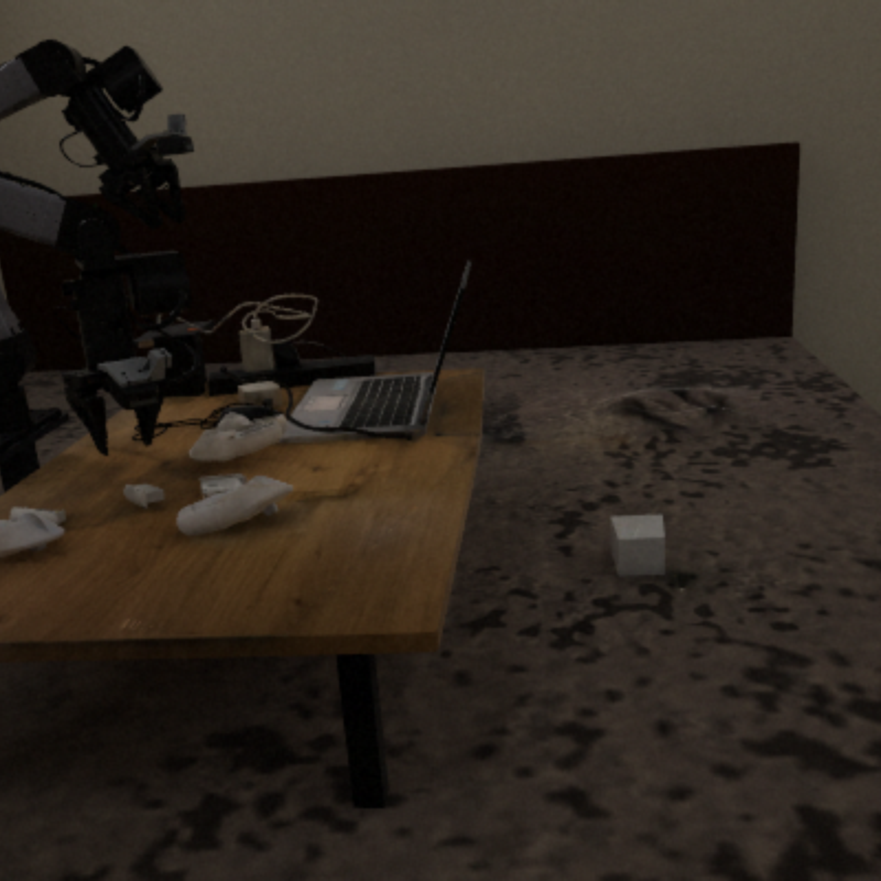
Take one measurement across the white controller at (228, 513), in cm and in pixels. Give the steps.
Actual span ≈ 12.4 cm
Edge pixels: (185, 535), (286, 484)
Span in pixels = √((286 − 185)² + (535 − 484)²) = 113 px
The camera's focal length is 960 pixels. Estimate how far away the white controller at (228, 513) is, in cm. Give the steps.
Depth = focal length × actual span ÷ span in pixels = 960 × 12.4 ÷ 113 = 105.3 cm
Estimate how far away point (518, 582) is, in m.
1.35
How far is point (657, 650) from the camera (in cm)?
115.0
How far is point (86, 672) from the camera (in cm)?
119.2
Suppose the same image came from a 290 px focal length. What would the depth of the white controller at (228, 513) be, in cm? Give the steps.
Depth = focal length × actual span ÷ span in pixels = 290 × 12.4 ÷ 113 = 31.8 cm
